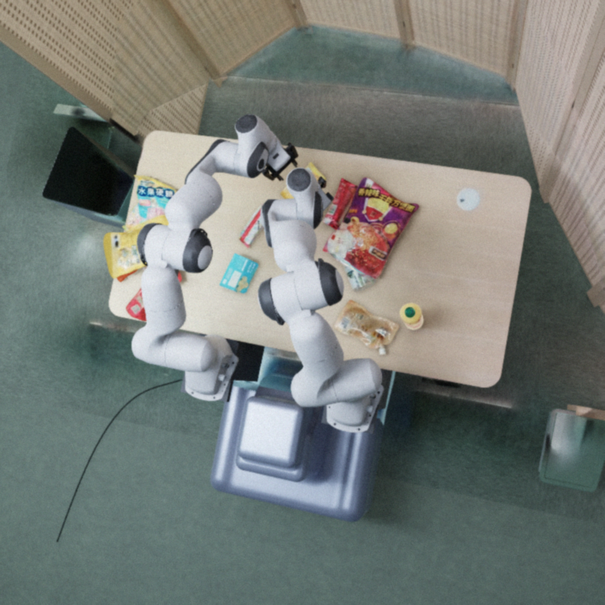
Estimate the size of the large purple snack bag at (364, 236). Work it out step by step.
Actual span: about 27.9 cm
Endpoints: (348, 266), (390, 193)
Span in the image = sqrt((390 - 348)^2 + (266 - 193)^2) = 84 px
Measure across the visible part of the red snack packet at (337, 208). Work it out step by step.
Actual span: about 16.4 cm
Endpoints: (330, 226), (350, 182)
Span in the image = sqrt((350 - 330)^2 + (226 - 182)^2) = 48 px
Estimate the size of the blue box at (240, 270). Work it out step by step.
Actual span: about 12.0 cm
Endpoints: (231, 290), (247, 258)
Span in the image = sqrt((247 - 231)^2 + (290 - 258)^2) = 36 px
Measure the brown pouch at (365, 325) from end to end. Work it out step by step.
Actual span: about 19.2 cm
Endpoints: (340, 312), (392, 339)
Span in the image = sqrt((392 - 340)^2 + (339 - 312)^2) = 59 px
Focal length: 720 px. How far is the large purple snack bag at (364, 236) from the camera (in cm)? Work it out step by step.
Depth = focal length * actual span / span in the image = 720 * 27.9 / 84 = 239.1 cm
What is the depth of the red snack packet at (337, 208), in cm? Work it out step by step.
Depth = focal length * actual span / span in the image = 720 * 16.4 / 48 = 246.0 cm
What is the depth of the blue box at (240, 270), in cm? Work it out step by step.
Depth = focal length * actual span / span in the image = 720 * 12.0 / 36 = 240.0 cm
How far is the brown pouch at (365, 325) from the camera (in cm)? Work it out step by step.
Depth = focal length * actual span / span in the image = 720 * 19.2 / 59 = 234.3 cm
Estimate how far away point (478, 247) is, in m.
2.299
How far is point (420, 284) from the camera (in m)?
2.326
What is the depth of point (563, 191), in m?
2.605
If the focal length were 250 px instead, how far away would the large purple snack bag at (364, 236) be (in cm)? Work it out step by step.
Depth = focal length * actual span / span in the image = 250 * 27.9 / 84 = 83.0 cm
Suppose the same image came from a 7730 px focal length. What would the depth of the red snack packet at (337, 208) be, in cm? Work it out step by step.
Depth = focal length * actual span / span in the image = 7730 * 16.4 / 48 = 2641.1 cm
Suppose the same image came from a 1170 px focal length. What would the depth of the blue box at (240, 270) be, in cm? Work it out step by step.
Depth = focal length * actual span / span in the image = 1170 * 12.0 / 36 = 390.0 cm
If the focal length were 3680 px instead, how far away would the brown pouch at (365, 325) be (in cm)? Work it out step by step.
Depth = focal length * actual span / span in the image = 3680 * 19.2 / 59 = 1197.6 cm
